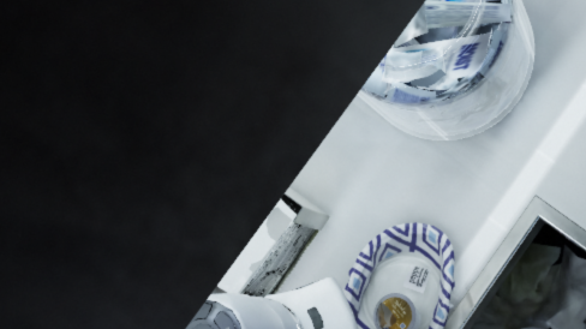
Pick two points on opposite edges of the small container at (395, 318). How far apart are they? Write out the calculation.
True size ~ 5.3 cm
Edge pixels: (373, 315), (420, 315)
Apparent size = 420 - 373 = 47 px
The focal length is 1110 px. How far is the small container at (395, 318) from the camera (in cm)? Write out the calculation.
Distance from the camera = focal length * true size / apparent size = 1110 * 5.3 / 47 = 125.2 cm
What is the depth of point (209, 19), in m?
0.507
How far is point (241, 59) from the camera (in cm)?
55.7
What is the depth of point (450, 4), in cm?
117.9
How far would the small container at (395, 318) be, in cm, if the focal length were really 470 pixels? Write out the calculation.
Distance from the camera = focal length * true size / apparent size = 470 * 5.3 / 47 = 53.0 cm
